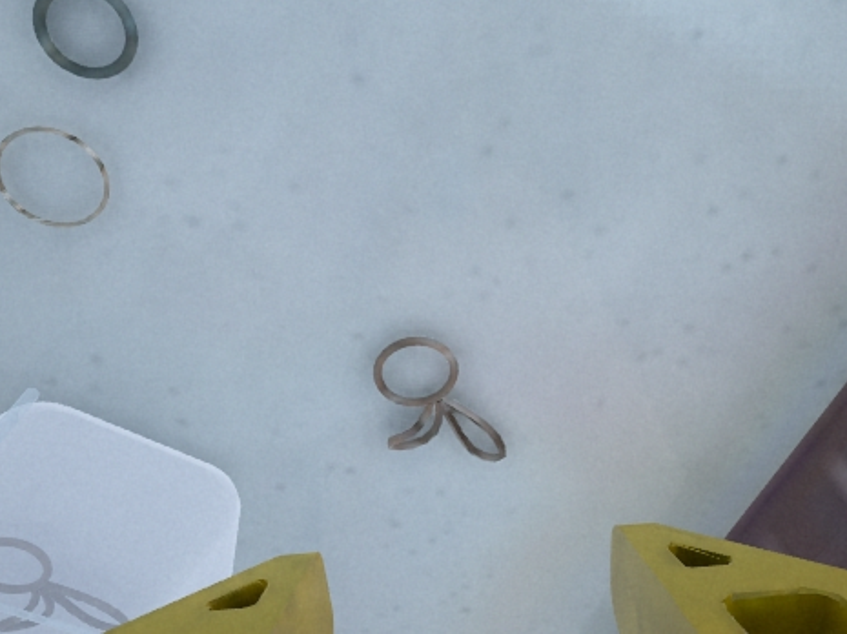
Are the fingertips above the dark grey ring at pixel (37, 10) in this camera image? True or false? False.
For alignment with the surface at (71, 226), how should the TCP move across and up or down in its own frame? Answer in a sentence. The alignment correction needed for the surface at (71, 226) in the gripper frame is 7.5 cm left and 2.6 cm up.
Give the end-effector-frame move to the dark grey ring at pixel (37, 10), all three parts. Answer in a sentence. The hand-frame displacement from the fingertips to the dark grey ring at pixel (37, 10) is 7.0 cm left, 6.6 cm up and 6.0 cm forward.
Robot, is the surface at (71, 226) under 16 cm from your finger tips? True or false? True
